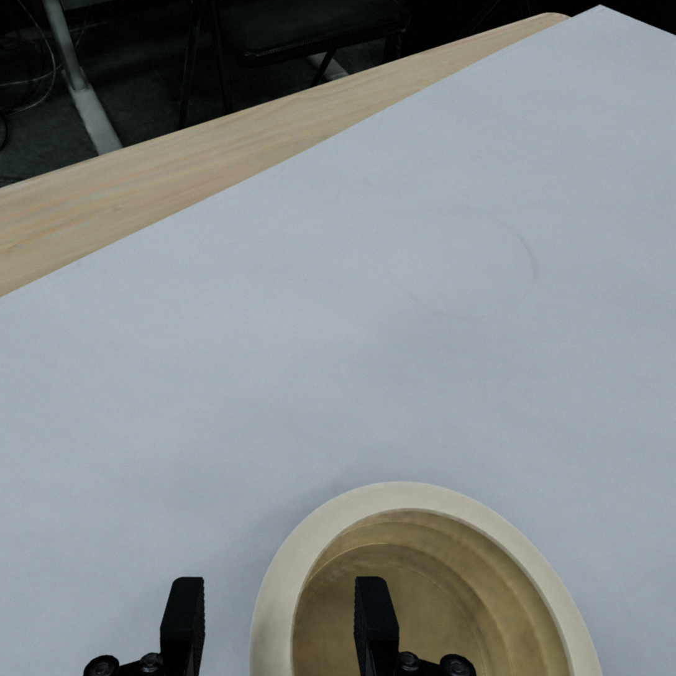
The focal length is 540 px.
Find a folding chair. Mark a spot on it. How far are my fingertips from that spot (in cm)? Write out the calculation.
Where the fingertips would meet: pixel (279, 616), depth ~ 14.0 cm
Folding chair: pixel (265, 0), depth ~ 111.3 cm
Ahead = object depth - fingertip depth = 111.3 - 14.0 = 97.3 cm
Right of the fingertips ~ -2.7 cm
Down from the fingertips ~ -69.4 cm
Distance = sqrt(ahead**2 + right**2 + down**2) = sqrt(97.3**2 + (-2.7)**2 + (-69.4)**2) = 119.5 cm
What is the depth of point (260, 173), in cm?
42.7
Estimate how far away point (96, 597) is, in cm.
24.9
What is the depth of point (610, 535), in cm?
25.6
